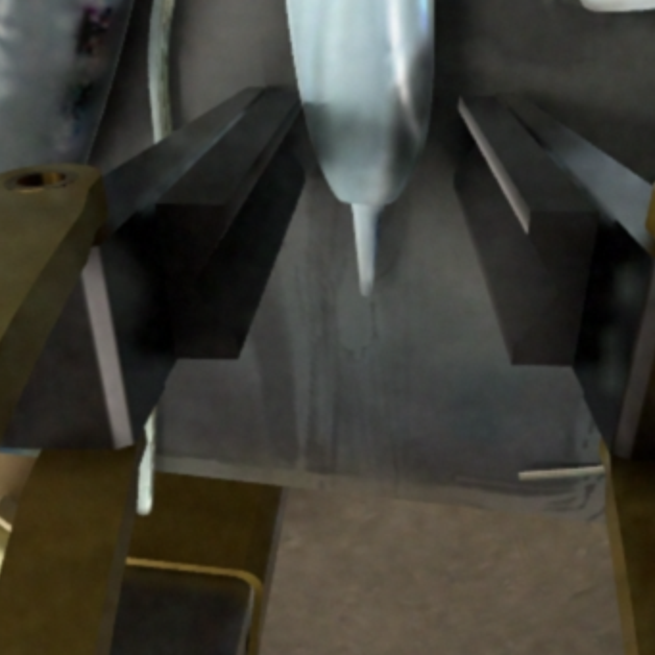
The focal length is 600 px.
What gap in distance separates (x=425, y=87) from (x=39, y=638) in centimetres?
10.0

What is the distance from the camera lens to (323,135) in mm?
116

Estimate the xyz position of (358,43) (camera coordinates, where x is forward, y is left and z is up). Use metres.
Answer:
(0.105, -0.006, 0.053)

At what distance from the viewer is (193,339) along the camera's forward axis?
7.4cm

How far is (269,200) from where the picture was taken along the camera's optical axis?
10.3cm

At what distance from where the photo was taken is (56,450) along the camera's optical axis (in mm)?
66

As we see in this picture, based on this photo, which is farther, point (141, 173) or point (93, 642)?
point (141, 173)

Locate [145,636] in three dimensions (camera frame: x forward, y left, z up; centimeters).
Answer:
(43.5, 11.4, -19.2)

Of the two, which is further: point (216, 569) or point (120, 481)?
point (216, 569)

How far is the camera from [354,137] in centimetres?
11.5

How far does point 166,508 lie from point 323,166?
0.437 metres

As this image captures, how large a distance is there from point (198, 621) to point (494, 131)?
432 millimetres

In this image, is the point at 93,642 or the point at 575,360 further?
the point at 575,360

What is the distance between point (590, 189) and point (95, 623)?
0.203 ft

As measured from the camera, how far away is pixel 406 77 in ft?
0.354

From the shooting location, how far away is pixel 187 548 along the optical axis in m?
0.479

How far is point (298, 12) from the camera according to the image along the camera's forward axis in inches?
4.10
